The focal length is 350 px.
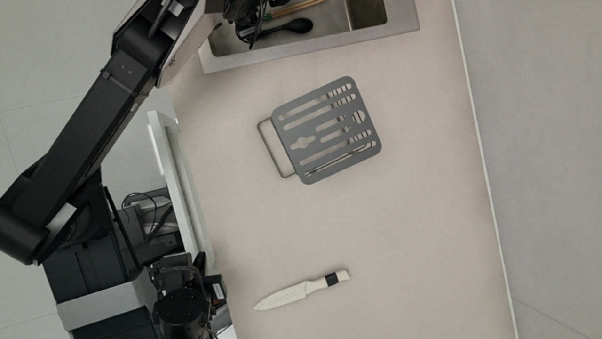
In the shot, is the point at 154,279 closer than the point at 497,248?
Yes

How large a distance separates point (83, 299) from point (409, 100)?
72.5cm

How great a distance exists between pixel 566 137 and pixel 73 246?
844mm

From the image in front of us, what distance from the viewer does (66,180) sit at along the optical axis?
45.0cm

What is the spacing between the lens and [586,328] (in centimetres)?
62.0

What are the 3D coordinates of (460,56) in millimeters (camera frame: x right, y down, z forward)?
(339, -241, 748)

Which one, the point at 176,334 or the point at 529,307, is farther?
the point at 529,307

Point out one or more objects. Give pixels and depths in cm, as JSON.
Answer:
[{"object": "wooden chopsticks", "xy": [281, 11], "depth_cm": 85.3}, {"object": "black spoon", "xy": [307, 24], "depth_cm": 85.5}, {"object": "white knife", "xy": [271, 302], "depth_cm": 69.5}, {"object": "dark grey rack", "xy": [309, 130], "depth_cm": 48.7}]

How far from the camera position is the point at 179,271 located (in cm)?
52.2

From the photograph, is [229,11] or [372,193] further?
[372,193]

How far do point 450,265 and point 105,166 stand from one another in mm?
1271

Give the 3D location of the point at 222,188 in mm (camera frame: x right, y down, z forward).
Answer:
(-151, 36, 672)

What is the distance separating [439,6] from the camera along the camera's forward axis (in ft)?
2.407

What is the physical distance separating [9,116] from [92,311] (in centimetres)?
108.7

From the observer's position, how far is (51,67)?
4.350 ft

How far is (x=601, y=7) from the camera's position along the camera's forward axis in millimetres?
469

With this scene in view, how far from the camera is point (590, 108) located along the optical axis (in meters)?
0.517

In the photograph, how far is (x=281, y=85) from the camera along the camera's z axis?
683mm
